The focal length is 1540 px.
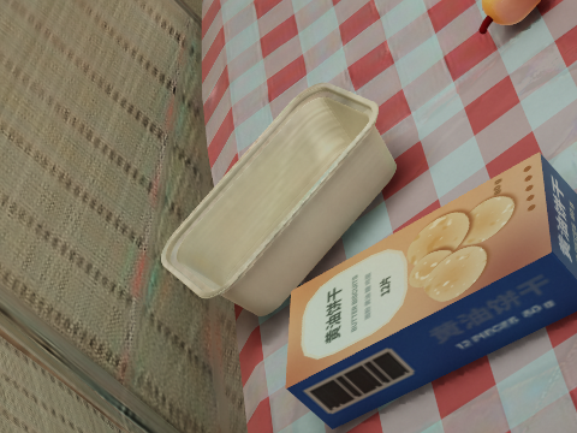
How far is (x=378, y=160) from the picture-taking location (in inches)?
42.56

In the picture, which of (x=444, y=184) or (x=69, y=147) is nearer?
(x=444, y=184)

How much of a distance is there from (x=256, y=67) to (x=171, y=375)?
11.41 inches

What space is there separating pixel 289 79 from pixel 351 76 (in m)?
0.09

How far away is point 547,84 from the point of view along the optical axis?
3.429 feet

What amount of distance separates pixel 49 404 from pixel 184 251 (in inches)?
6.89

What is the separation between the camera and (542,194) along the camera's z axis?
2.916 feet

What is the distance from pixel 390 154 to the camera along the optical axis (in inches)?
43.00

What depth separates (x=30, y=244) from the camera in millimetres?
1327

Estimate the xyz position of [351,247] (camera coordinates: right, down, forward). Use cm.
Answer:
(4.4, 2.2, 107.8)

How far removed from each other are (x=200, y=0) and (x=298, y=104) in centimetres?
118.5

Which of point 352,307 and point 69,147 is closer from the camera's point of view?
point 352,307

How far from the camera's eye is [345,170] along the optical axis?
1.07m

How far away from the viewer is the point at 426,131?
3.648 ft

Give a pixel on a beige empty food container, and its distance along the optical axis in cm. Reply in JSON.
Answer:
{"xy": [346, 154], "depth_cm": 105.4}

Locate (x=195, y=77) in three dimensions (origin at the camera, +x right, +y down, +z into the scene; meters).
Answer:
(-0.096, -0.143, 1.579)

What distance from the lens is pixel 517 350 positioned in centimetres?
88.7

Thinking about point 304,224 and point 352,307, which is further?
point 304,224
